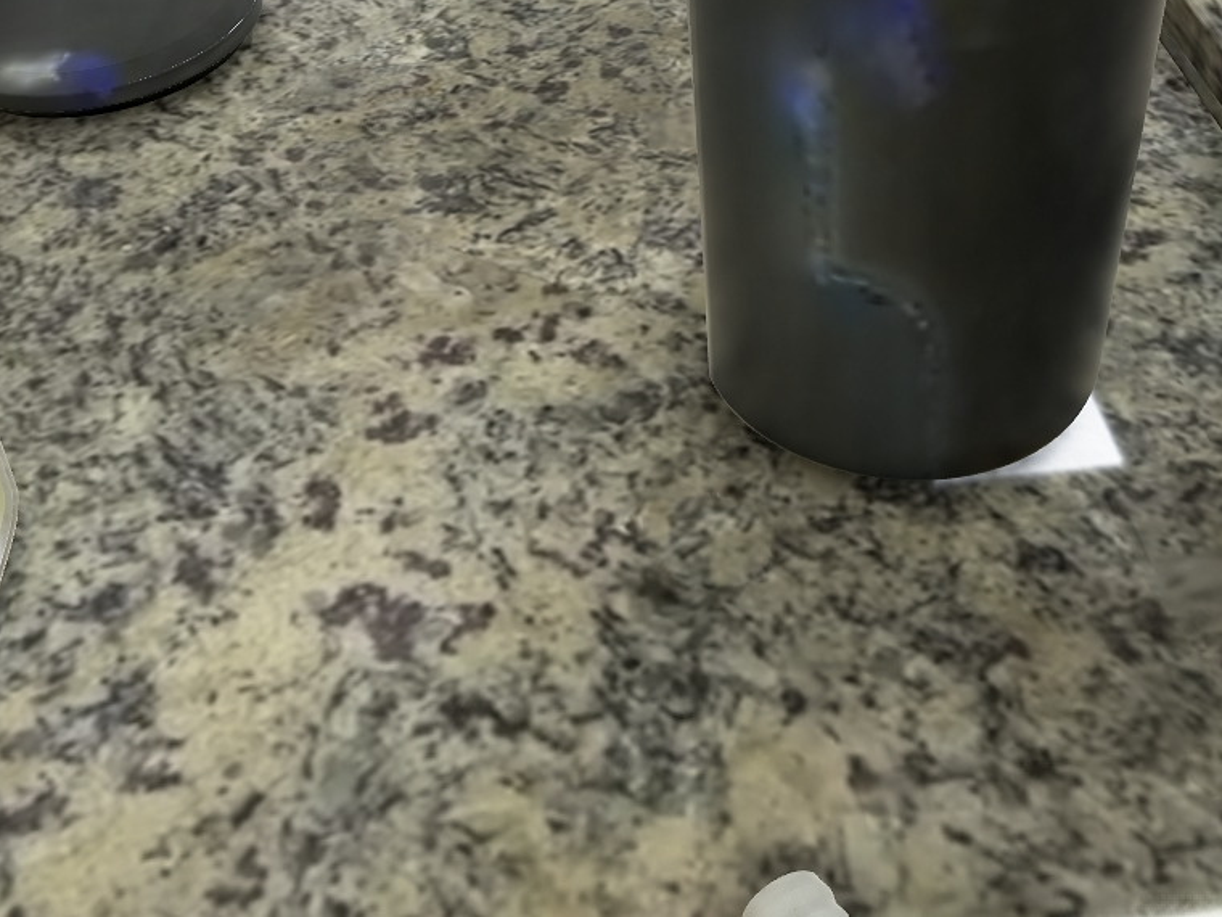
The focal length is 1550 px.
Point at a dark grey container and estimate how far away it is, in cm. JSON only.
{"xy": [944, 160], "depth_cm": 37.8}
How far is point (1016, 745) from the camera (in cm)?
37.8
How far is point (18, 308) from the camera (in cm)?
52.7
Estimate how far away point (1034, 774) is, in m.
0.372
